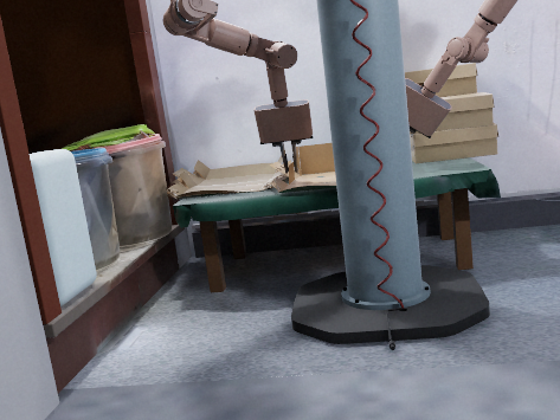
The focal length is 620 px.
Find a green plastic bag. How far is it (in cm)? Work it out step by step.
Position in the image: (90, 141)
Opposite edges: (68, 144), (151, 130)
Apparent size = sqrt((151 - 68)**2 + (144 - 130)**2) = 84 px
True size ~ 24.7 cm
Distance from the camera = focal length * true size / apparent size = 620 * 24.7 / 84 = 182.3 cm
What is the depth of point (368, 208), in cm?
137.0
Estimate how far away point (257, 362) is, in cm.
127.6
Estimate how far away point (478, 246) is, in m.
1.901
